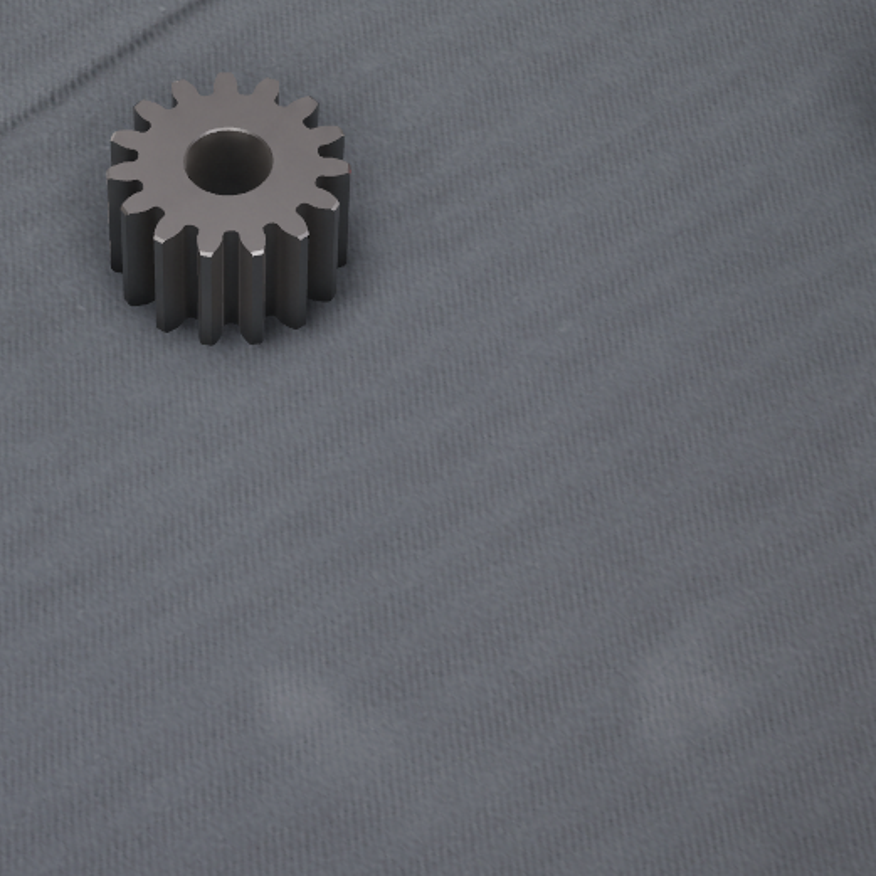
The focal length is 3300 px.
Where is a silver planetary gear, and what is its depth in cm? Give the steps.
Position in the image: (226, 226)
Endpoints: (224, 72), (234, 324)
Apparent size = √((234 - 224)² + (324 - 72)²) = 252 px
Physical size ≈ 4.5 cm
Distance = focal length · physical size / apparent size = 3300 · 4.5 / 252 = 58.9 cm
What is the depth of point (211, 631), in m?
0.54
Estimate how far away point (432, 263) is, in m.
0.59
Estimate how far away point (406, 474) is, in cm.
56.1
